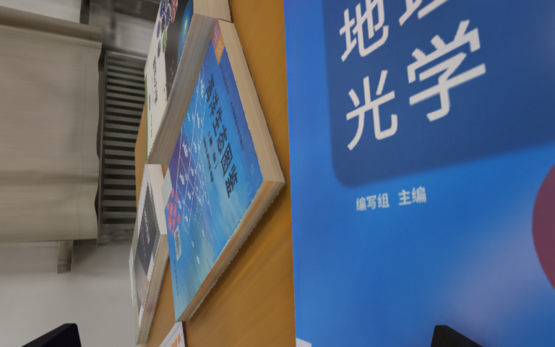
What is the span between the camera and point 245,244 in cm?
28.7

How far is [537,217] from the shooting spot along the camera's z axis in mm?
92

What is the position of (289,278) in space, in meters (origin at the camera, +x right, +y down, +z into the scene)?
(0.007, 0.065, 0.225)

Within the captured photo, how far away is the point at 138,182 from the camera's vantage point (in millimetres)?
850

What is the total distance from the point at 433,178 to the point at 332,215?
0.183 ft

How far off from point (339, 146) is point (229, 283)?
0.19 meters

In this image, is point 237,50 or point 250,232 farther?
point 237,50

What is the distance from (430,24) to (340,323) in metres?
0.12

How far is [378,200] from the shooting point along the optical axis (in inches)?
5.56

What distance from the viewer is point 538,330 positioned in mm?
90

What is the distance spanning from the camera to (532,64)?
0.10 m

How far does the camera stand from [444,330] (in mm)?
97

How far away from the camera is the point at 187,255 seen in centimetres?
37.8

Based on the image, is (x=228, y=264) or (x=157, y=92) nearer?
(x=228, y=264)

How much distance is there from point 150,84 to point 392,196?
48.1 centimetres

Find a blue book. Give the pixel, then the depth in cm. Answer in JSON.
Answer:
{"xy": [243, 170], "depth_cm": 25.5}

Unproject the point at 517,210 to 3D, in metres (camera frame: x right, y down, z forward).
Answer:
(0.063, 0.010, 0.096)

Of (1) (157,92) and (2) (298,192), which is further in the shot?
(1) (157,92)
